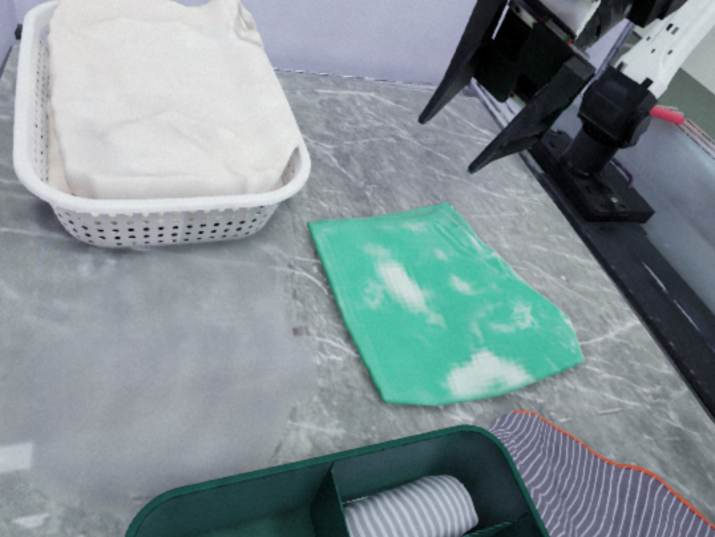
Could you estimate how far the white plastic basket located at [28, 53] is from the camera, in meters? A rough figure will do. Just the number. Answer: 0.50
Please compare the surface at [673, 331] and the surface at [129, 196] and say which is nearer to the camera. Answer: surface at [129, 196]
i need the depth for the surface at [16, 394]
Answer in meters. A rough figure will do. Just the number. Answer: 0.37
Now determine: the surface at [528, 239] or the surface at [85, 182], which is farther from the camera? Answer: surface at [528, 239]
